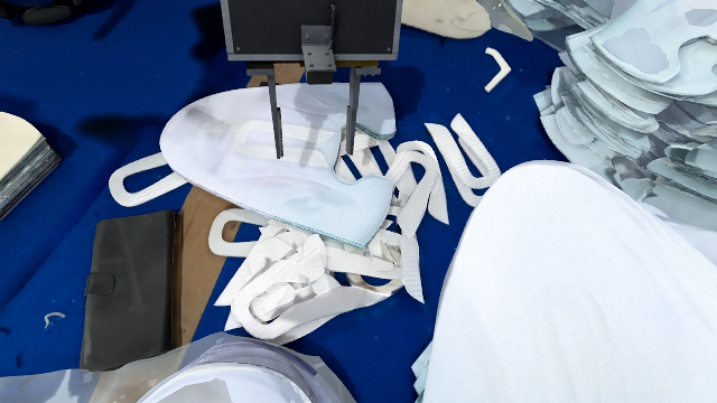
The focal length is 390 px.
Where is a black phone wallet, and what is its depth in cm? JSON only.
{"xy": [119, 300], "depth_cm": 41.2}
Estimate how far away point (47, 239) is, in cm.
45.6
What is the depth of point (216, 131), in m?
0.537
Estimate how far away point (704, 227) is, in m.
0.449
